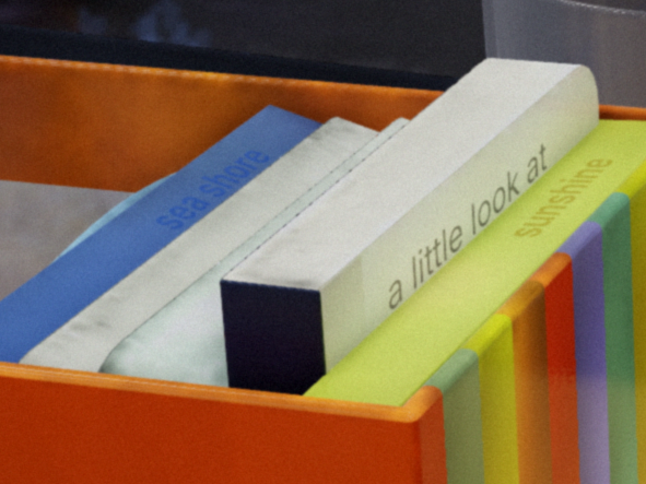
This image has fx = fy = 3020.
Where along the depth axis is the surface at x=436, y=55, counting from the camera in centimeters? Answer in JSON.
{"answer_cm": 76.8}
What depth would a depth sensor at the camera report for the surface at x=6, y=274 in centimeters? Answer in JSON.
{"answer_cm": 47.9}
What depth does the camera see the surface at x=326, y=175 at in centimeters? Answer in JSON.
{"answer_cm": 41.8}
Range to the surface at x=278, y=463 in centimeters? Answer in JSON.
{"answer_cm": 34.1}
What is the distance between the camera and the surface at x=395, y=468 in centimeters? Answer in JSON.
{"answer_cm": 33.5}
